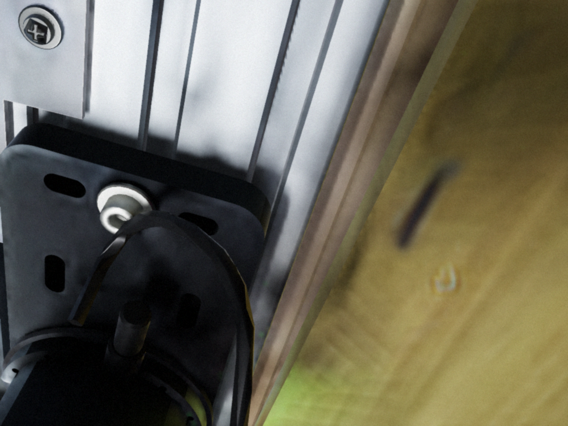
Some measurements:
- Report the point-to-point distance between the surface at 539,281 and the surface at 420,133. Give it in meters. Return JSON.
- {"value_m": 0.059}
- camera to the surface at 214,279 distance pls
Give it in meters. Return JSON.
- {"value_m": 0.175}
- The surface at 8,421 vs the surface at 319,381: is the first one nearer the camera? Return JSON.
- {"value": true}
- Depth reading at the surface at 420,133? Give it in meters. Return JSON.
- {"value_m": 0.153}
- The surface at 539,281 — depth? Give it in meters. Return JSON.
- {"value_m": 0.176}
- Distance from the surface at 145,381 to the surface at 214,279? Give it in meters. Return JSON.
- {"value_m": 0.046}
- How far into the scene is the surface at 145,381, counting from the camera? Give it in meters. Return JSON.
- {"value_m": 0.195}
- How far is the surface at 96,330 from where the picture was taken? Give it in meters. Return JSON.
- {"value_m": 0.195}
